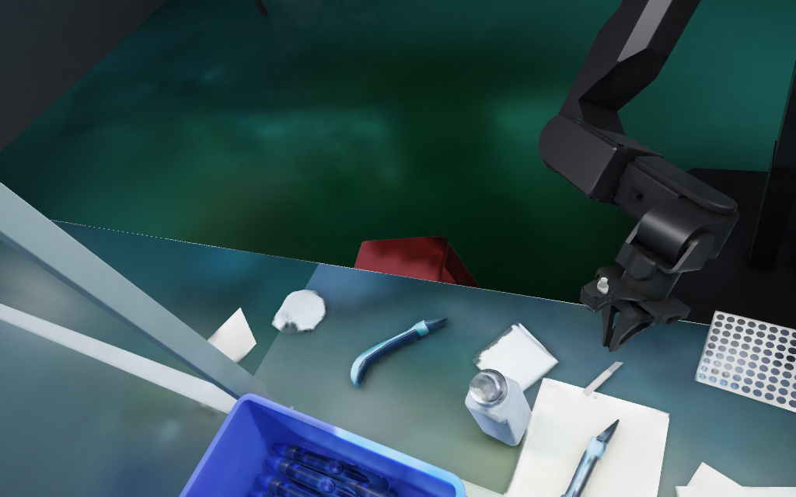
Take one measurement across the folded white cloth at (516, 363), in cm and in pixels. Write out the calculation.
True size ≈ 9.6 cm
Endpoints: (494, 340), (535, 382)
Size in pixels = √((535 - 494)² + (382 - 340)²) = 59 px
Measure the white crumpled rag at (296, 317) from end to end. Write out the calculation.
True size ≈ 10.3 cm
Endpoints: (283, 332), (318, 293)
Size in pixels = √((318 - 283)² + (332 - 293)²) = 52 px
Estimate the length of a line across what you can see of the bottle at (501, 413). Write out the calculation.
True size ≈ 7.4 cm
Endpoints: (478, 424), (527, 402)
Size in pixels = √((527 - 478)² + (424 - 402)²) = 54 px
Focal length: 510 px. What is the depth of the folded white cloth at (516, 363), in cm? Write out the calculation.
Depth = focal length · true size / size in pixels = 510 · 9.6 / 59 = 83.0 cm
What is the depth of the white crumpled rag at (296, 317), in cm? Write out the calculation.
Depth = focal length · true size / size in pixels = 510 · 10.3 / 52 = 101.0 cm
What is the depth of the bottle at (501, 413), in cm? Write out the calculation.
Depth = focal length · true size / size in pixels = 510 · 7.4 / 54 = 69.9 cm
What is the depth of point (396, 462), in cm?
59.7
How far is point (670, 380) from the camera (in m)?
0.701
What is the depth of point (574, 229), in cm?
184.7
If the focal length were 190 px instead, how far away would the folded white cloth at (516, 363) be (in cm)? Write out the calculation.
Depth = focal length · true size / size in pixels = 190 · 9.6 / 59 = 30.9 cm
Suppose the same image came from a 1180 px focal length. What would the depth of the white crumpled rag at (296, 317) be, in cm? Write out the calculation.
Depth = focal length · true size / size in pixels = 1180 · 10.3 / 52 = 233.7 cm
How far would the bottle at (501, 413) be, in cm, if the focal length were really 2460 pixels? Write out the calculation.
Depth = focal length · true size / size in pixels = 2460 · 7.4 / 54 = 337.1 cm
